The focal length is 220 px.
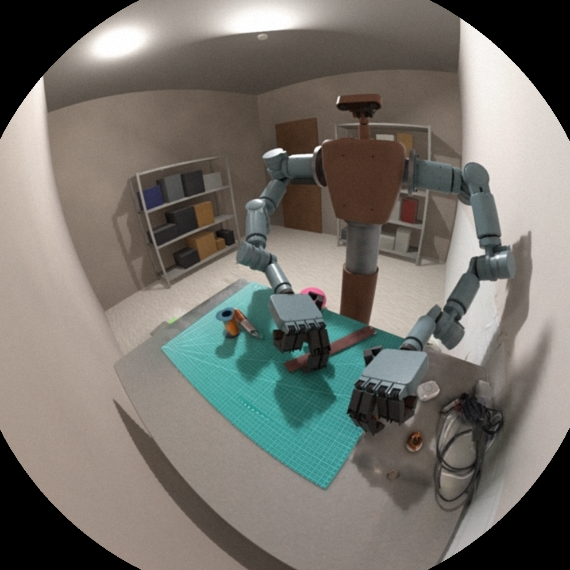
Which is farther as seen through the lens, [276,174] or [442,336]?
[276,174]

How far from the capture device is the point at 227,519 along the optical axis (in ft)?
0.719

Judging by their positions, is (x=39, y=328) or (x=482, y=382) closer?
(x=39, y=328)

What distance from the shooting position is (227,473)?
303 millimetres

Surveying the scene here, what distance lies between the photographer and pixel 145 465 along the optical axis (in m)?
0.330

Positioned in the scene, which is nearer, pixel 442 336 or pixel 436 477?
pixel 436 477

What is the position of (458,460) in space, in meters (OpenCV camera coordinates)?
(0.352, 0.357, 0.243)

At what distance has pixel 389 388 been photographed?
0.301m

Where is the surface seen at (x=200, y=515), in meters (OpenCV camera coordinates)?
(-0.211, 0.574, 0.301)

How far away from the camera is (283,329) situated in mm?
457

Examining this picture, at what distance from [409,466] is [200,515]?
0.503 m

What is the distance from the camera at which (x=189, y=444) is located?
35.3 cm

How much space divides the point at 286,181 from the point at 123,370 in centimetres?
94.9

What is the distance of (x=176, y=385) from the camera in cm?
48.7

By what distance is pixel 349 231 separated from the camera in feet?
2.607

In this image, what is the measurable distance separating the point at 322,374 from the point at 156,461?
563 mm

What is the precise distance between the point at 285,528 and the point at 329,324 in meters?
0.542

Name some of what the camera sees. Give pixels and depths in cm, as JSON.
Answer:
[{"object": "copper wire spool", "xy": [228, 313], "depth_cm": 62.8}, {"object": "reddish-brown strip", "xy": [345, 342], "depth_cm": 56.7}]
